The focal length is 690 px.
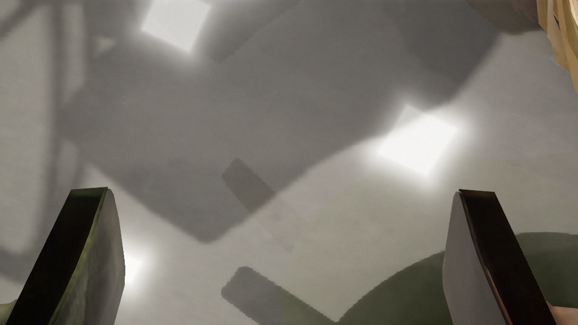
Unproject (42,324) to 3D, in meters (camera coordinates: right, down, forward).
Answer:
(-0.032, 0.021, 0.090)

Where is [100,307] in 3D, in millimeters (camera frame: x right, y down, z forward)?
(-29, 23, 108)

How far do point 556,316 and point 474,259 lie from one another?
14 mm

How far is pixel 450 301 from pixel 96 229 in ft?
0.203

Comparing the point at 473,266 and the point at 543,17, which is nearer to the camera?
the point at 473,266

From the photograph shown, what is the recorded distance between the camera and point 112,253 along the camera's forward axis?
11.7cm

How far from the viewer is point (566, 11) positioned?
7.52 inches

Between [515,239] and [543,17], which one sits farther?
[543,17]

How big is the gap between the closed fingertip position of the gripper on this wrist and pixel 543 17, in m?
0.110

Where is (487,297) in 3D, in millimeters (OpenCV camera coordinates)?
(28, 19, 99)

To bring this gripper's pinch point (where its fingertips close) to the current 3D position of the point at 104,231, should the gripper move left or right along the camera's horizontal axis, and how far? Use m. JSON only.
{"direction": "left", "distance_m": 0.029}

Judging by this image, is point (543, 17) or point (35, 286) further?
point (543, 17)

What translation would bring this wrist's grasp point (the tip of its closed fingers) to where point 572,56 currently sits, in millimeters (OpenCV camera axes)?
(80, -39, 67)

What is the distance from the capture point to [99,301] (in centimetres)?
10.8

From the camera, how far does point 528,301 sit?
95 mm

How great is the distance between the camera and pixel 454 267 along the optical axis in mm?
119

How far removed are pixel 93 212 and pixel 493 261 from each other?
6.3cm

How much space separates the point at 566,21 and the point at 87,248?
5.87 inches

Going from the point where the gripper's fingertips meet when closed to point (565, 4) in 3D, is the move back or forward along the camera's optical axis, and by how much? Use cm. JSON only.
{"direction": "forward", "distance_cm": 6.3}

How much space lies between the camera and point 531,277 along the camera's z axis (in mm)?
99

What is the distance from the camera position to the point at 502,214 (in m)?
0.111

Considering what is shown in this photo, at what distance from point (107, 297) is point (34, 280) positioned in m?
0.017

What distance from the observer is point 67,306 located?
0.095 m

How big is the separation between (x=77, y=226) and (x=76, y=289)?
13 millimetres

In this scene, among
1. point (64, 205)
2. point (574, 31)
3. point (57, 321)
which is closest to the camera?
point (57, 321)

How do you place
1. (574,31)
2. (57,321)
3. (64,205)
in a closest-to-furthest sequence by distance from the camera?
(57,321)
(64,205)
(574,31)

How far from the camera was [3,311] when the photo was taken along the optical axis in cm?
9.6
